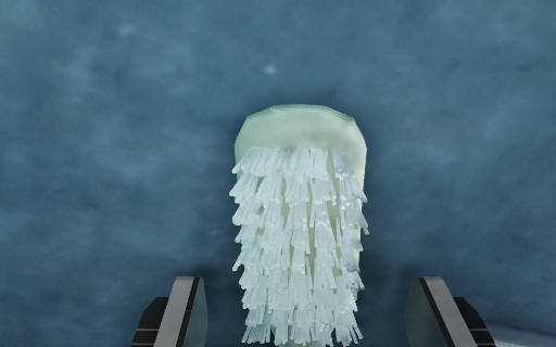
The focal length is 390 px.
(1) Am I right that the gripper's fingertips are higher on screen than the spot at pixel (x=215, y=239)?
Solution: no
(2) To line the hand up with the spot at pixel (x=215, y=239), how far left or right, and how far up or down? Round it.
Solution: 3 cm to the left, 1 cm up
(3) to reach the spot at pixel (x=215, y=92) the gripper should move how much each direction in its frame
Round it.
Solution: 2 cm to the left, 6 cm up, 1 cm forward
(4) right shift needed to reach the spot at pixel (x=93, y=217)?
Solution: no
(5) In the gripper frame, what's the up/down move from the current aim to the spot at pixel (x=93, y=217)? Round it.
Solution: 2 cm up
